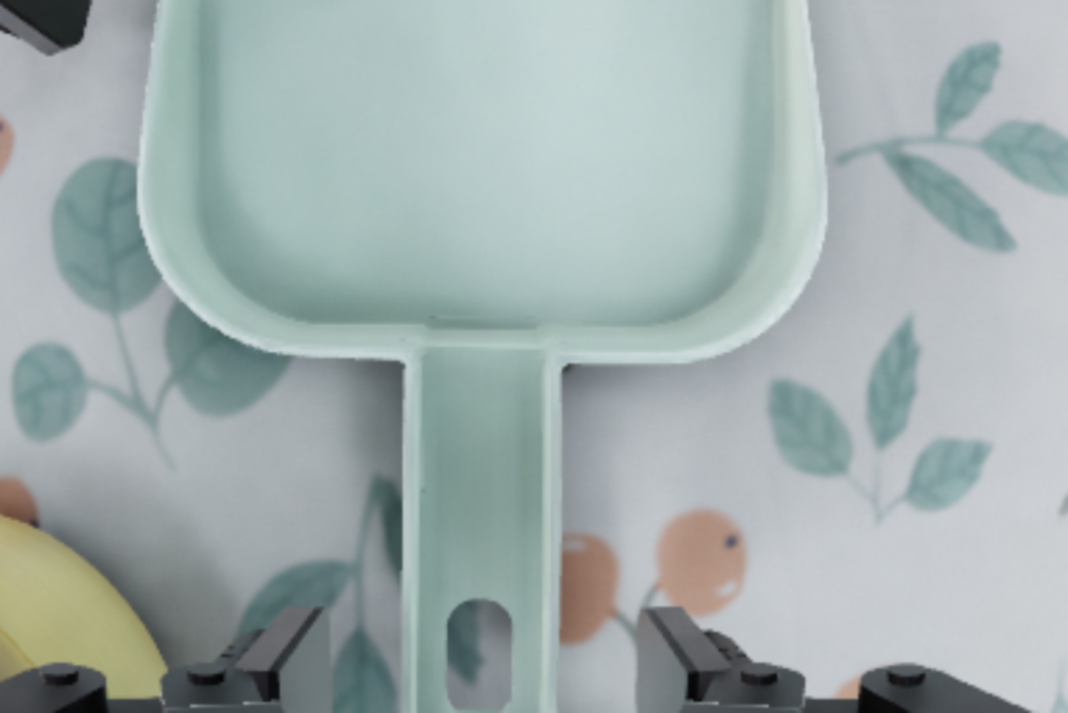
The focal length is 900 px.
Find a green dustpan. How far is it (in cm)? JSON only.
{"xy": [496, 130], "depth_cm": 18.9}
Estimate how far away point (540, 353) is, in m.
0.163
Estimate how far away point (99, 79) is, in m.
0.192
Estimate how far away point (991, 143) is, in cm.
19.2
